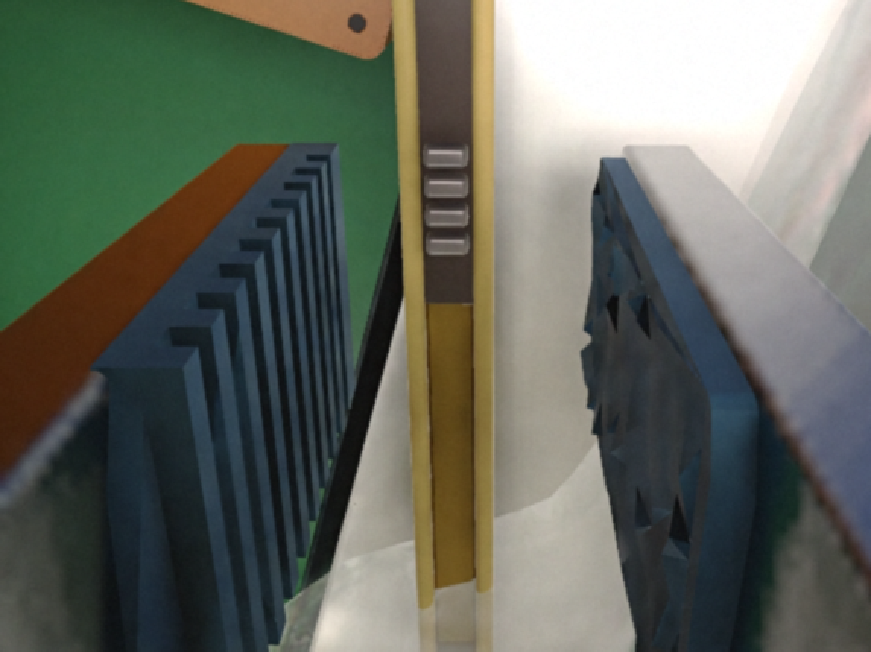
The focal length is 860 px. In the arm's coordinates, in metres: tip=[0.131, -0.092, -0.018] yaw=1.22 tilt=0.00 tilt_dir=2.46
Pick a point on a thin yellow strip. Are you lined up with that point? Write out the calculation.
Thin yellow strip: at (455, 449)
Where the gripper would land: (469, 204)
Gap right in the image ≈ -0.002 m
Gap up in the image ≈ -0.033 m
Image right, in the arm's axes = (cos(yaw), sin(yaw)) = (cos(1.22), sin(1.22)) = (0.344, 0.939)
Image up, in the arm's axes = (-sin(yaw), cos(yaw)) = (-0.939, 0.344)
Move = gap right × image right + gap up × image up = -0.002 × (0.344, 0.939) + (-0.033) × (-0.939, 0.344) = (0.030, -0.013) m
Goal = tip + move = (0.131, -0.092) + (0.030, -0.013) = (0.161, -0.105) m
Length of the move = √(0.030² + (-0.013)²) = 0.033 m
Lined up (within 0.02 m)? 0.033 ≥ 0.02, so no
